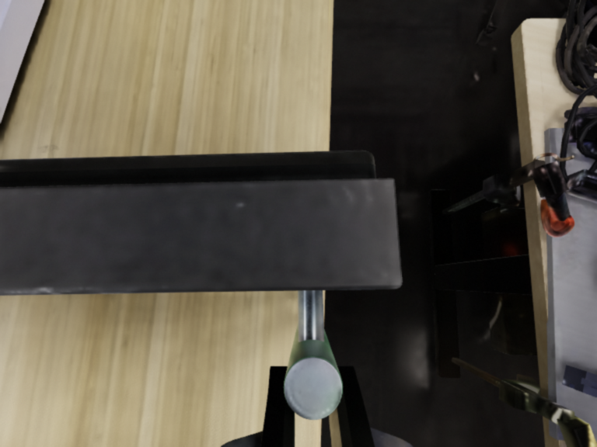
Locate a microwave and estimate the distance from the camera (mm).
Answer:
[302,220], 66 mm

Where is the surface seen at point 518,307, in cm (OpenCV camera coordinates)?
(65.5, 25.2, 95.4)

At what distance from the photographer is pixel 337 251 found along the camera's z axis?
0.07m

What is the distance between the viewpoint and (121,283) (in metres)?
0.07

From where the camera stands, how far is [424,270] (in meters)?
1.19

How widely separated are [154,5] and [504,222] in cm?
105.7

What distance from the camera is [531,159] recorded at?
421 millimetres

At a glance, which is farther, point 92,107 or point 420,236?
point 420,236

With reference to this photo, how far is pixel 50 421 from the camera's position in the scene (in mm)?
295

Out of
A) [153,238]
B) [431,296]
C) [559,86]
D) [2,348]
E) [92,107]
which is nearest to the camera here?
[153,238]

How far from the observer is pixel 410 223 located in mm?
1224

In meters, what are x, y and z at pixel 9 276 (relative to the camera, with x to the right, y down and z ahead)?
(-0.059, 0.011, 0.066)

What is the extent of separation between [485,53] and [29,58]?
155.9 cm

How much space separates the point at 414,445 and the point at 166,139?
1.25 m

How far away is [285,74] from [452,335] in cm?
102.2

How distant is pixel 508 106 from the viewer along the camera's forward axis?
4.263 ft

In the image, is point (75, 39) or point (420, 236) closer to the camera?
point (75, 39)

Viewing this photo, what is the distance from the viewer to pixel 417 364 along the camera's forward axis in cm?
113.2
